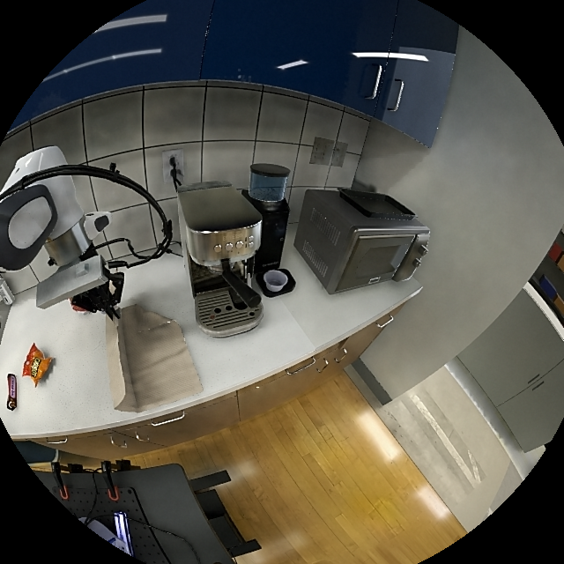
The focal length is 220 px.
Seen from the camera, of the silver espresso machine near (x=217, y=227) and the toaster oven near (x=336, y=262) the further one is the toaster oven.
Seen from the camera, of the drip tray grid near (x=226, y=296) and the surface at (x=220, y=499) the further one is the surface at (x=220, y=499).
Seen from the camera, of the cupboard door near (x=409, y=75) and the low cabinet door near (x=216, y=419) the further one is the low cabinet door.
Seen from the camera, of the black tray near (x=378, y=202) and the beige cloth near (x=144, y=354) the further one is the black tray.
Seen from the camera, of the surface at (x=376, y=263) and the surface at (x=149, y=384) the further one is the surface at (x=376, y=263).
Seen from the camera, of the surface at (x=271, y=389) and the surface at (x=270, y=70) the further one is the surface at (x=271, y=389).
The segment joining the drip tray grid near (x=226, y=296) and the silver espresso machine near (x=217, y=227) has a length of 26.3 cm.
